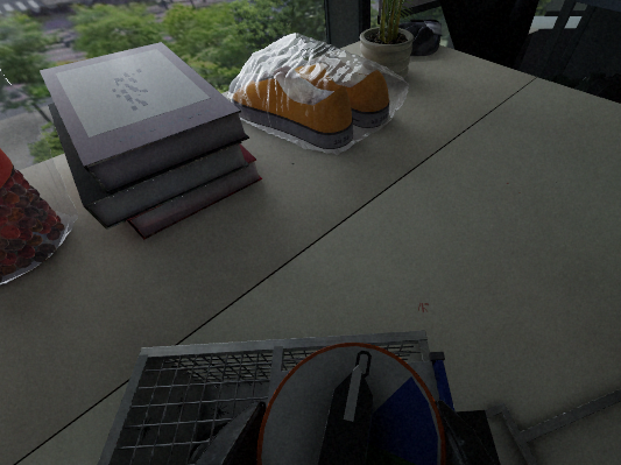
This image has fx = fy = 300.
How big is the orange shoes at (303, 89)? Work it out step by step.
Physical span ≈ 26.7 cm
Edge pixels: (244, 64), (385, 125)
Span in the image = √((385 - 244)² + (125 - 64)²) = 154 px
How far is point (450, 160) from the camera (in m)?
0.45
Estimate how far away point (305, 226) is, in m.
0.37
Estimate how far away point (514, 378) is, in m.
0.26
